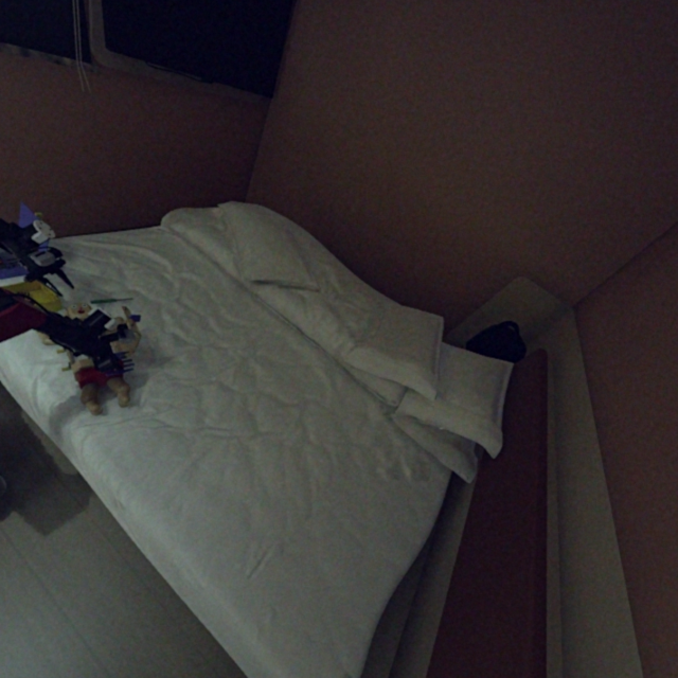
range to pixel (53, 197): 1.91m.
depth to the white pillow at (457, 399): 1.42m.
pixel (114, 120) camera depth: 1.89m.
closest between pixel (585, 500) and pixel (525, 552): Pixel (525, 552).
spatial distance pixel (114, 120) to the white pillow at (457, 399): 2.60m.
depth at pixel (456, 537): 1.25m.
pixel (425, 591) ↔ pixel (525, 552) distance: 0.55m.
